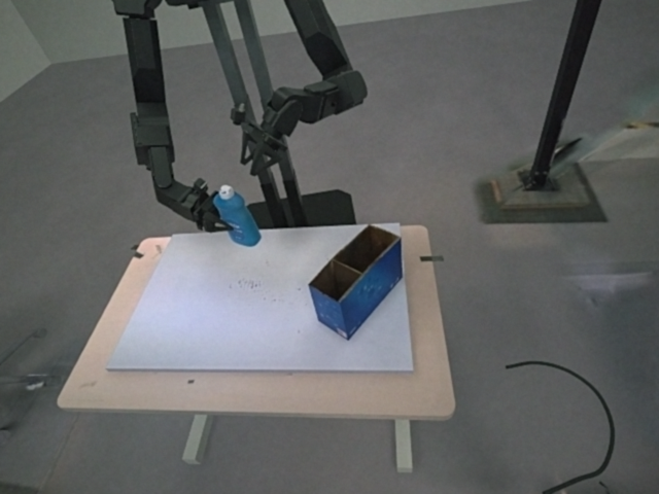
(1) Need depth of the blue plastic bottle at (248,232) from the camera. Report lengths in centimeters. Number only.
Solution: 102.4
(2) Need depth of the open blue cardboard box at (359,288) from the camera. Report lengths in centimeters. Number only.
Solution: 92.6
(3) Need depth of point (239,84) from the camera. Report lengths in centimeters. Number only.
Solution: 131.1
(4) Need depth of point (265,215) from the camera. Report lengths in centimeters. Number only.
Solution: 201.5
